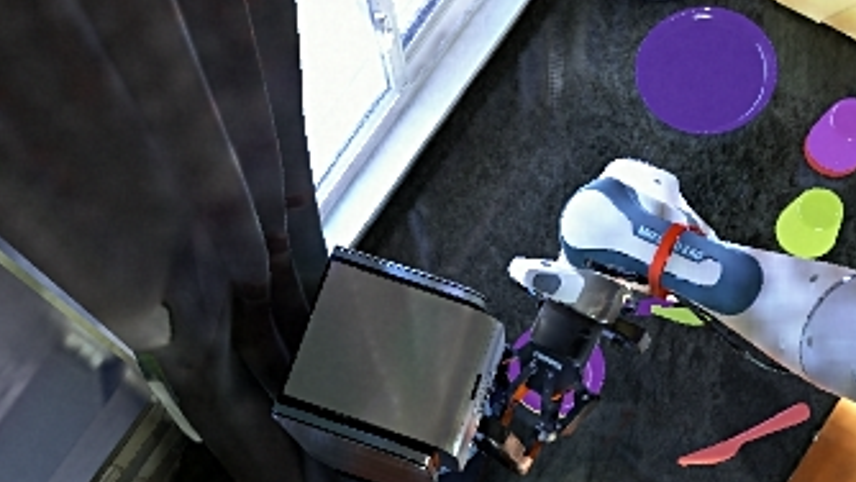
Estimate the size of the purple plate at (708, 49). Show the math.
Physical size ≈ 18.3 cm
Opposite edges: (636, 70), (775, 70)
Size in pixels = 775 − 636 = 139 px
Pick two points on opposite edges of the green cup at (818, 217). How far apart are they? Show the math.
Physical size ≈ 9.6 cm
Opposite edges: (786, 249), (837, 199)
Size in pixels = √((837 − 786)² + (249 − 199)²) = 71 px
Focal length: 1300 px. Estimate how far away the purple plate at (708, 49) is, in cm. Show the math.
Depth = focal length × physical size / size in pixels = 1300 × 18.3 / 139 = 171.2 cm
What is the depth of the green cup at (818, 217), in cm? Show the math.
Depth = focal length × physical size / size in pixels = 1300 × 9.6 / 71 = 175.8 cm
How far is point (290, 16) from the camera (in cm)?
115.1
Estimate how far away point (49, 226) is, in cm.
95.2
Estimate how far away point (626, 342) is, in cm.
153.2
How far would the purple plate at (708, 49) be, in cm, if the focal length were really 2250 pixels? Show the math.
Depth = focal length × physical size / size in pixels = 2250 × 18.3 / 139 = 296.2 cm
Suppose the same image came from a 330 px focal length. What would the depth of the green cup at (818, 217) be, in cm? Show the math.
Depth = focal length × physical size / size in pixels = 330 × 9.6 / 71 = 44.6 cm
